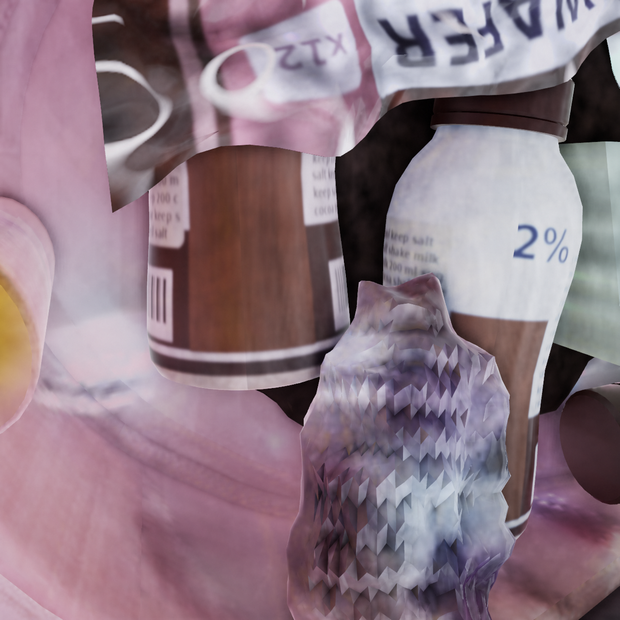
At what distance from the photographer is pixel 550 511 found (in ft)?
0.818

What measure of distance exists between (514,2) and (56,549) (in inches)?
6.35

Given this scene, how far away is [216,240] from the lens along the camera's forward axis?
0.165m

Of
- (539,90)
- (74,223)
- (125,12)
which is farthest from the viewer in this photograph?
(74,223)

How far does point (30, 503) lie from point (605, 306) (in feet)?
0.537

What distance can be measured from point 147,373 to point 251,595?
0.236 feet

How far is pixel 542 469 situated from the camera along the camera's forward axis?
26.3 cm

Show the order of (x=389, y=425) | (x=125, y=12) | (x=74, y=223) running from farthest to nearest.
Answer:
(x=74, y=223)
(x=389, y=425)
(x=125, y=12)

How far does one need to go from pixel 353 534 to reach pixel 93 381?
9.7 centimetres

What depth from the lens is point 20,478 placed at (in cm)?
15.8

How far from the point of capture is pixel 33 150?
0.198 m

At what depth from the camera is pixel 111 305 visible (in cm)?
21.1

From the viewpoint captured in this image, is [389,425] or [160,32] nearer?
[160,32]

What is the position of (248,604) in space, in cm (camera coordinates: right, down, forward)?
(-1.6, 7.5, 18.2)

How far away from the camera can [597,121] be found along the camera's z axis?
0.228 m

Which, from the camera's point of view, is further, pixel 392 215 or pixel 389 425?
pixel 392 215

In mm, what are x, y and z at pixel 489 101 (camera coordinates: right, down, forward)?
(46, -54, 184)

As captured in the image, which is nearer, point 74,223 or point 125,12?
point 125,12

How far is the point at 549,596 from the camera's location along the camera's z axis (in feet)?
0.698

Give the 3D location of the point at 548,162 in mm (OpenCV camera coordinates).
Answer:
(62, -39, 185)

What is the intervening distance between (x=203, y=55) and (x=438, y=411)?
9.2 cm

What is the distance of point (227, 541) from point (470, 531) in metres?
0.073

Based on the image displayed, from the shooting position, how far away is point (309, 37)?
141 millimetres
